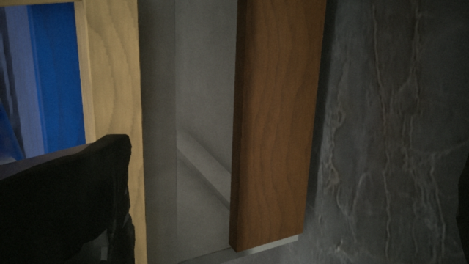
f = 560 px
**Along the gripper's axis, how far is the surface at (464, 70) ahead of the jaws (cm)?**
6.4 centimeters

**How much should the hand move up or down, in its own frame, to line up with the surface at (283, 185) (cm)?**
5.7 centimeters down

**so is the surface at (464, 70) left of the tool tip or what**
no

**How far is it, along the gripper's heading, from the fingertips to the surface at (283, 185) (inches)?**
3.7 inches

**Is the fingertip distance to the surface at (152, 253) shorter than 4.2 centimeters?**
no

